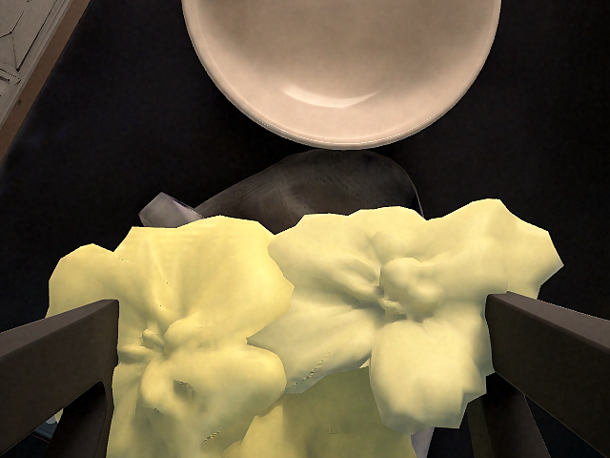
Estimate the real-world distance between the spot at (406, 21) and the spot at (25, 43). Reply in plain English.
roughly 61.6 centimetres
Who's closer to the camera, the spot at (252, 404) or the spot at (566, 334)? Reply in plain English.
The spot at (566, 334), I think.
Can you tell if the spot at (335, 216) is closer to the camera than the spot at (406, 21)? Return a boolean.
True
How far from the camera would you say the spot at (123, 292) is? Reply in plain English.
Close to 10.8 centimetres.
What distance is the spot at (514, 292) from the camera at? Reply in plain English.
Estimated at 10.0 centimetres.
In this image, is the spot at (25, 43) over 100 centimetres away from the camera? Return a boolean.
False
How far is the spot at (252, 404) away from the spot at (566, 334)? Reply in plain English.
I'd say 4.4 centimetres.
